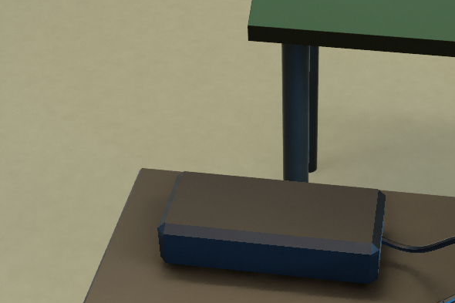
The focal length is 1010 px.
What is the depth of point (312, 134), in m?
1.823
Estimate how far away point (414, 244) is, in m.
0.664
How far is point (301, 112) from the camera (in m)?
1.165
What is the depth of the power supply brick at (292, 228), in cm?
63.8
